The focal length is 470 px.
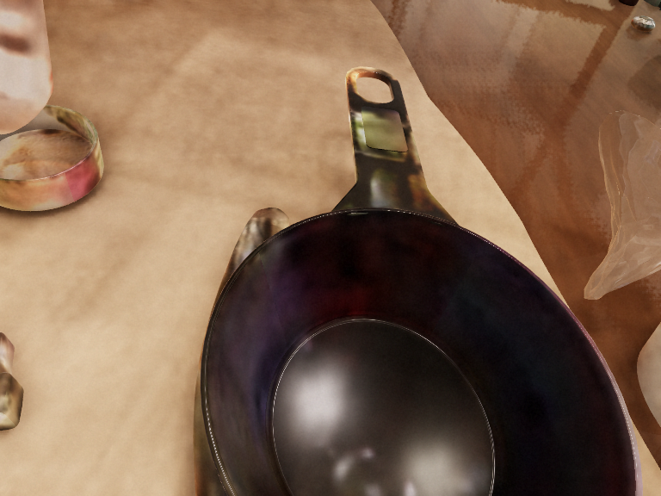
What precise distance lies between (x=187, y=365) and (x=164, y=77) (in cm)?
14.7

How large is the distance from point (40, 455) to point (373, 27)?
278 mm

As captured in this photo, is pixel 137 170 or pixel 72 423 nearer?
pixel 72 423

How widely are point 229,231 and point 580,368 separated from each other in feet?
0.373

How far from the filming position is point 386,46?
0.276 meters

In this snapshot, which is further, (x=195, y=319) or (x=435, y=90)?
(x=435, y=90)

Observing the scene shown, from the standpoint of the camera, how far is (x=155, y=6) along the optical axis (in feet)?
0.818

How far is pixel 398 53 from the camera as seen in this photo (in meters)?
0.271

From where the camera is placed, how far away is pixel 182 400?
11.8 centimetres

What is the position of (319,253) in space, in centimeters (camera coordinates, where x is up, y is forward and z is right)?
(-0.2, 12.7, -0.3)

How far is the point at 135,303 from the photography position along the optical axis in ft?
0.456

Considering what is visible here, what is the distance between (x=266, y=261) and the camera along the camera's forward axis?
0.375 ft

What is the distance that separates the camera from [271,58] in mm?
239

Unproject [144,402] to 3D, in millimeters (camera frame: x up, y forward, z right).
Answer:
(-39, 118, -47)

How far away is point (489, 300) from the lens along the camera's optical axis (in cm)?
12.7

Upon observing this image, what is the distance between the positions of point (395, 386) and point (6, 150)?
162mm

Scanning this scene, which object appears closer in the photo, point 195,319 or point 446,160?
point 195,319

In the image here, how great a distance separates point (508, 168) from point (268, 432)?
0.172 metres

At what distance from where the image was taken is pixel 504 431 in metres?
0.120

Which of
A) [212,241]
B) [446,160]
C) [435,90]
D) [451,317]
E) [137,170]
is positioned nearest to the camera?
[451,317]

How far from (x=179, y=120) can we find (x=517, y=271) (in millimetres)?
151

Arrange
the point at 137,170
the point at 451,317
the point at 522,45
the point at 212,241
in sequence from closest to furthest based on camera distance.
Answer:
the point at 451,317
the point at 212,241
the point at 137,170
the point at 522,45

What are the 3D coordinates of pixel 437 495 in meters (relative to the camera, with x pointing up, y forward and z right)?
(-0.058, 0.110, 0.025)
